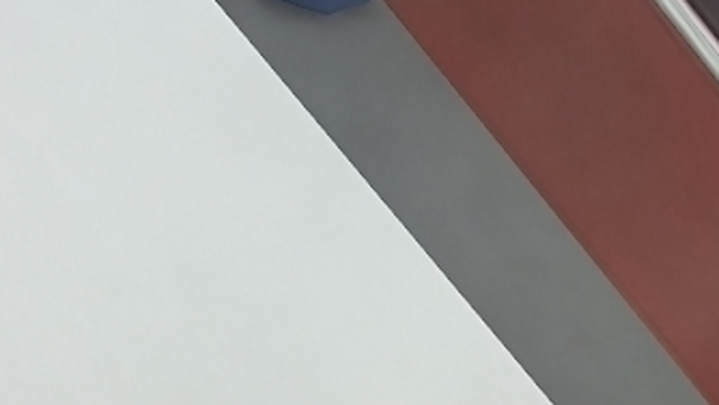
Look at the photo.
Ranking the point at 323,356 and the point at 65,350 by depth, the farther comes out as the point at 323,356.
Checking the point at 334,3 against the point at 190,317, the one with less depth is the point at 190,317.
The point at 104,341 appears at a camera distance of 372 millimeters.
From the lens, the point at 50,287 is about 369 millimeters away.
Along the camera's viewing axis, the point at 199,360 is 392 millimeters out.
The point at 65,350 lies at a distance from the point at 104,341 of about 13 millimeters.
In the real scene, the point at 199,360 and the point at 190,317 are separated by 13 millimeters, point to point.
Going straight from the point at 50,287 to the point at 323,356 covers 94 millimeters.
